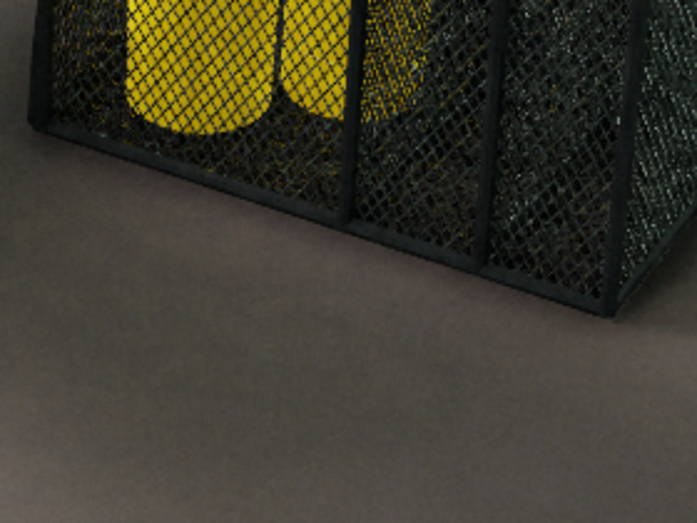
the black mesh pen holder @ (509,28) distance to camera (cm): 82.7
measured depth of point (382,372) (cm): 83.3
camera depth of point (424,302) (cm): 85.3
